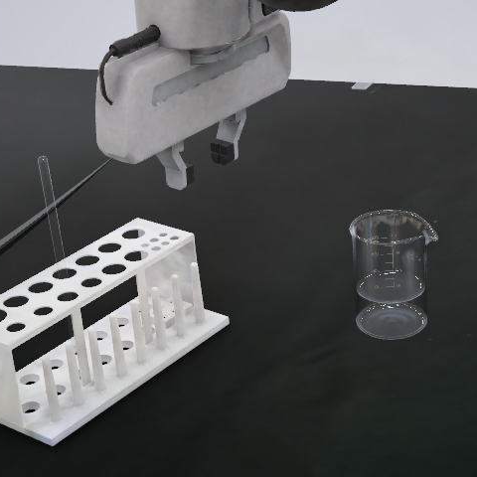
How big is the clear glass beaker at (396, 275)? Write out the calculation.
True size ≈ 11.6 cm
Edge pixels: (392, 209), (400, 338)
Size in the image = √((400 − 392)² + (338 − 209)²) = 129 px
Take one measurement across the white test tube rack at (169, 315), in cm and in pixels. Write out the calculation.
True size ≈ 13.4 cm
Edge pixels: (50, 266), (124, 397)
Size in the image = √((124 − 50)² + (397 − 266)²) = 150 px
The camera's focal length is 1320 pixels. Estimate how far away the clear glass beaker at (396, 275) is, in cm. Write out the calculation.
Depth = focal length × true size ÷ size in the image = 1320 × 11.6 ÷ 129 = 118.7 cm
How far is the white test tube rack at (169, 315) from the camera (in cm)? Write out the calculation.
Depth = focal length × true size ÷ size in the image = 1320 × 13.4 ÷ 150 = 117.9 cm
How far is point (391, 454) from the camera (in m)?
1.019
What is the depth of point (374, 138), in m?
1.598
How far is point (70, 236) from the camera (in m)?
1.416
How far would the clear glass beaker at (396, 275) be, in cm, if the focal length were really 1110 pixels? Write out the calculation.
Depth = focal length × true size ÷ size in the image = 1110 × 11.6 ÷ 129 = 99.8 cm
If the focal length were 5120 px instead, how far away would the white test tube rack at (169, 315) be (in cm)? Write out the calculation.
Depth = focal length × true size ÷ size in the image = 5120 × 13.4 ÷ 150 = 457.4 cm
